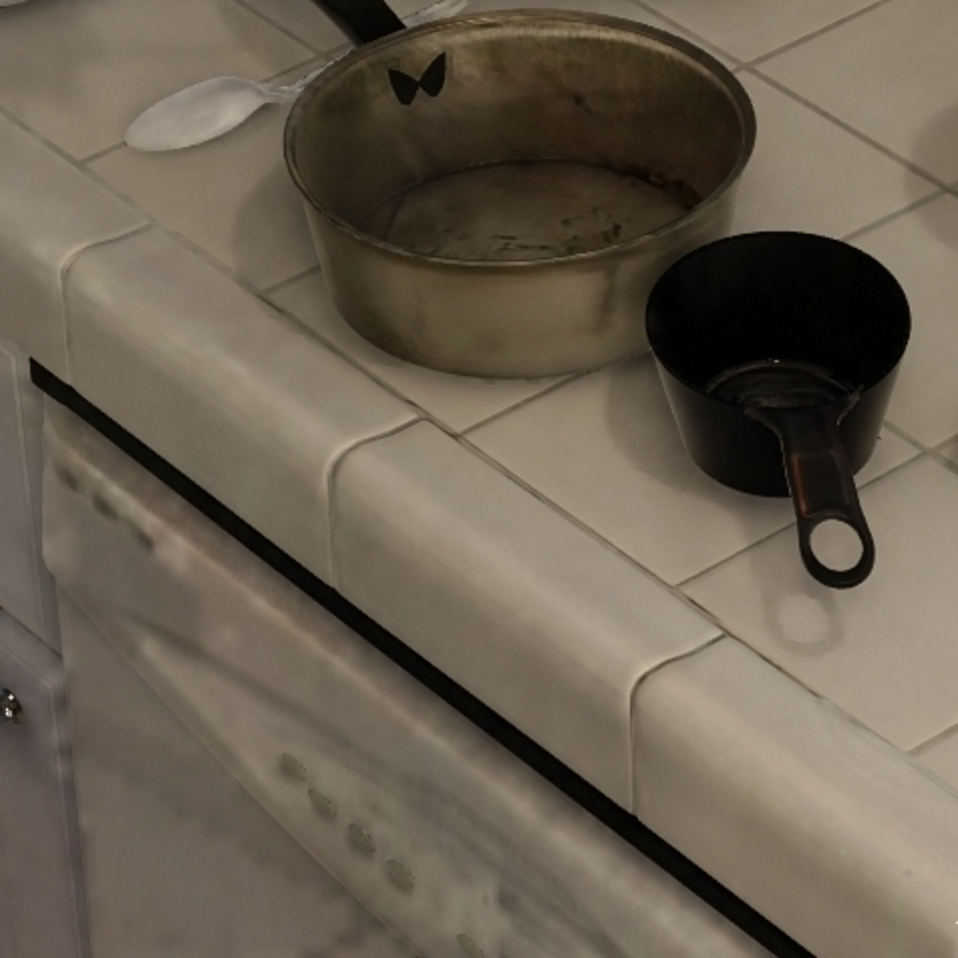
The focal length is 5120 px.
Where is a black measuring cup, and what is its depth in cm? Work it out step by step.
Pixel: (783, 377)
Edges: (664, 386), (883, 420)
Span in the image = sqrt((883 - 664)^2 + (420 - 386)^2) = 222 px
Actual span ≈ 7.3 cm
Depth = focal length * actual span / span in the image = 5120 * 7.3 / 222 = 168.4 cm
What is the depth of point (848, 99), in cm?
188.4
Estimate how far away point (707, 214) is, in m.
1.729
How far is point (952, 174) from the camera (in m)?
1.842
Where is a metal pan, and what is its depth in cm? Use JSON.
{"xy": [518, 228], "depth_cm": 181.2}
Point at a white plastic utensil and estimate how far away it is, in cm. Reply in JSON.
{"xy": [222, 103], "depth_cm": 186.5}
